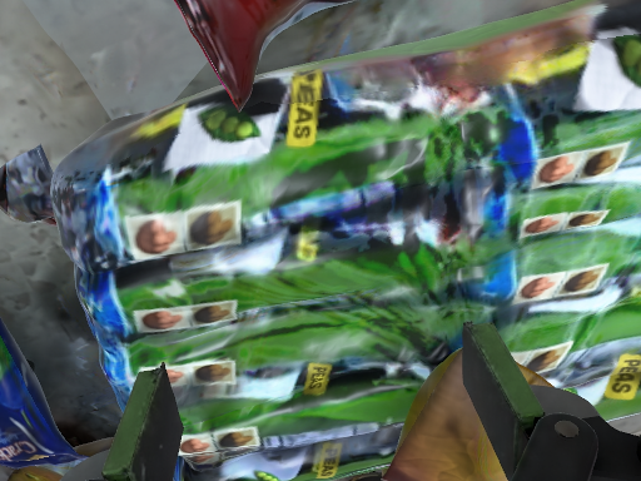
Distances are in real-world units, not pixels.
- the spot at pixel <180, 219>–the spot at pixel <384, 138> distance: 9 cm.
- distance between the spot at pixel <194, 202> and the spot at pixel <601, 26>: 19 cm.
- estimated depth of the spot at pixel <384, 138>: 22 cm.
- depth to the spot at pixel <472, 467>: 22 cm.
